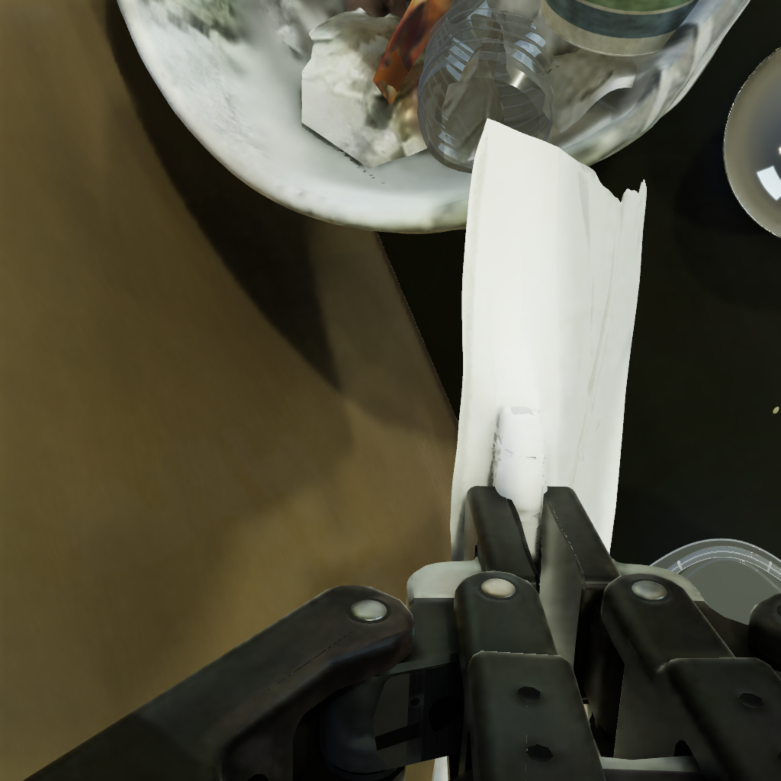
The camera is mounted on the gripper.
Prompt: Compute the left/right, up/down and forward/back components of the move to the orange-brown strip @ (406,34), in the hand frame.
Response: left 9 mm / up 113 mm / forward 286 mm

